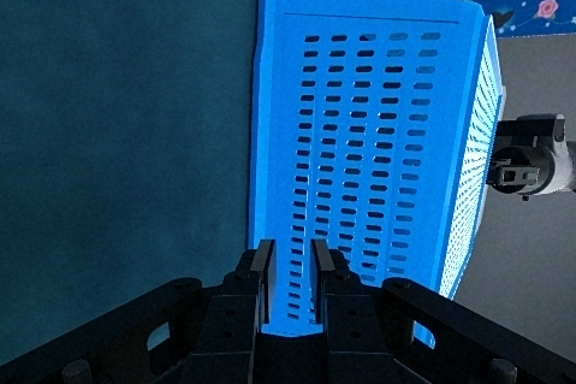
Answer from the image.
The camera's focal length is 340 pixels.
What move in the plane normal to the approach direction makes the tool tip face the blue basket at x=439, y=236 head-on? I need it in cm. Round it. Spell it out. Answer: Right eight centimetres, then up zero centimetres.
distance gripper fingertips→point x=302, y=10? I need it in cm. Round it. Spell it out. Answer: Thirteen centimetres.
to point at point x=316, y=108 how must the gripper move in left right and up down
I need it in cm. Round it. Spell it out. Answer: Right one centimetre, then up seven centimetres.
